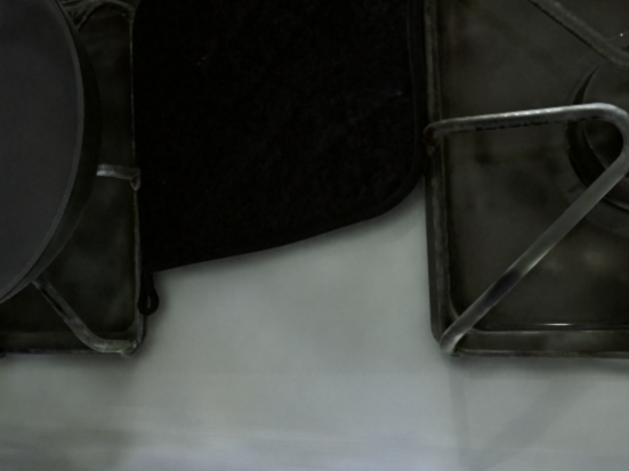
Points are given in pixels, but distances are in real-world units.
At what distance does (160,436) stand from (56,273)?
134 mm

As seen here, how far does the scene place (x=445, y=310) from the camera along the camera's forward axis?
340 millimetres

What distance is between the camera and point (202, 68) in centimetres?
38.7

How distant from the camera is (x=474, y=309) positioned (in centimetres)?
30.0

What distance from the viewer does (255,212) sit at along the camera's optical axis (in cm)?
36.9

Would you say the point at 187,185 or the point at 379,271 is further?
the point at 187,185

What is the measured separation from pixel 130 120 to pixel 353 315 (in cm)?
19.8

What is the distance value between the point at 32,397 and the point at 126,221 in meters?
0.126

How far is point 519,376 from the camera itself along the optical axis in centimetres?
32.8

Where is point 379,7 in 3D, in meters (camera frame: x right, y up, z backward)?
(0.034, 0.119, -0.351)

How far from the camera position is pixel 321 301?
36.2 centimetres

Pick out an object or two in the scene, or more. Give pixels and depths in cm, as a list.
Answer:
- black quilted pot holder [325, 68]: 35.9 cm

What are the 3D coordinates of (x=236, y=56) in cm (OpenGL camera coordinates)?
(-4.4, 10.1, -38.0)

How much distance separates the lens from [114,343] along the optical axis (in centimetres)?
38.4

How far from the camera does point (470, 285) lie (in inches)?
13.98

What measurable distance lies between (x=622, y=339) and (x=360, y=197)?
5.51 inches

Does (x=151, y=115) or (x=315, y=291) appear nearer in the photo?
(x=315, y=291)

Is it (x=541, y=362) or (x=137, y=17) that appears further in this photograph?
(x=137, y=17)
